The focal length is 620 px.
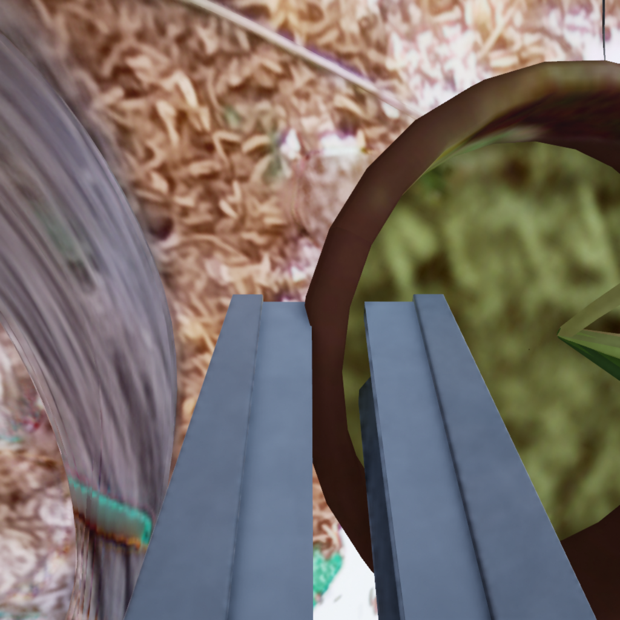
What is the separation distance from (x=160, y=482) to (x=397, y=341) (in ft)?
0.330

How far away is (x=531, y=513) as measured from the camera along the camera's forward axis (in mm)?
62

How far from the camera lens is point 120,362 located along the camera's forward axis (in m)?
0.156

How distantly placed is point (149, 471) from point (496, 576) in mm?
121

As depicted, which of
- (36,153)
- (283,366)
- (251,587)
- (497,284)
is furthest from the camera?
(36,153)

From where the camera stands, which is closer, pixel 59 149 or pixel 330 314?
pixel 330 314

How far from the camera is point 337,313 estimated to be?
0.089 metres

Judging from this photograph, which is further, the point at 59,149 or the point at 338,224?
the point at 59,149

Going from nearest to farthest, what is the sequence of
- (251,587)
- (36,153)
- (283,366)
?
1. (251,587)
2. (283,366)
3. (36,153)

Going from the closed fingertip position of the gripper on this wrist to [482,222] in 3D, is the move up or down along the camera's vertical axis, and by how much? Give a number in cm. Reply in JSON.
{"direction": "up", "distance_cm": 2.5}

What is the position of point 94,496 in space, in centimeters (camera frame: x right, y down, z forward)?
(-5.5, 4.8, 15.9)

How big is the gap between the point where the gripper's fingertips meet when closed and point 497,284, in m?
0.038

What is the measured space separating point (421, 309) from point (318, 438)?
0.024 metres

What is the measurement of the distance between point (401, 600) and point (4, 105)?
0.463ft

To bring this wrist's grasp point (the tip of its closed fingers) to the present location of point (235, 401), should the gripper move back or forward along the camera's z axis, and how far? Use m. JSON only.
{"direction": "back", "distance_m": 0.023}

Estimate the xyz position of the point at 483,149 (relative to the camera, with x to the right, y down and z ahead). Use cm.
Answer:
(3.2, -3.0, 11.4)

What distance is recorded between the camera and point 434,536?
0.199 ft

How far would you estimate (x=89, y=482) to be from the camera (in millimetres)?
159

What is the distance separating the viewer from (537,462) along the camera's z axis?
12.1 centimetres

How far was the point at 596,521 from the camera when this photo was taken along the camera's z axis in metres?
0.125

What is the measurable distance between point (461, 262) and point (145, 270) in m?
0.083

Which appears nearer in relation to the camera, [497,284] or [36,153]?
[497,284]

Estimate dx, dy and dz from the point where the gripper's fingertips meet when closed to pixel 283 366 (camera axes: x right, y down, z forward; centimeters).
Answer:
(-0.8, -0.1, -1.7)

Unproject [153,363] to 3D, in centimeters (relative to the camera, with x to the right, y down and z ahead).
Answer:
(-4.0, 1.4, 15.9)

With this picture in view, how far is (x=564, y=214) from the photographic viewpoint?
0.119 m

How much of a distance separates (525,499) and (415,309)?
0.036m

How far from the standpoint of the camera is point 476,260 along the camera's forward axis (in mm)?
115
